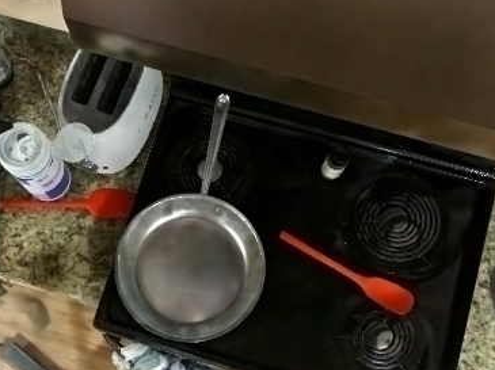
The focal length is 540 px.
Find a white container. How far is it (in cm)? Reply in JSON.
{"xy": [45, 163], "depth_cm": 111.5}
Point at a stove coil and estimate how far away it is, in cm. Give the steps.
Pixel: (398, 221)
Edge pixels: (356, 203), (436, 238)
Size in the image = sqrt((436 - 356)**2 + (238 - 203)**2) = 87 px
Real size ~ 18.4 cm
Depth = focal length * real size / size in the image = 540 * 18.4 / 87 = 114.2 cm
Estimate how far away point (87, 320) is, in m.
2.094
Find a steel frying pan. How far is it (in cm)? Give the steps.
Pixel: (193, 252)
Edge pixels: (165, 197), (265, 267)
Size in the image = sqrt((265 - 165)**2 + (267 - 197)**2) = 122 px
Real size ~ 26.0 cm
Depth = focal length * real size / size in the image = 540 * 26.0 / 122 = 115.1 cm
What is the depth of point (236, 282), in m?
1.166
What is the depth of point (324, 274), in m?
1.179
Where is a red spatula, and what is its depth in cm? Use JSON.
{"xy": [107, 202], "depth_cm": 127.7}
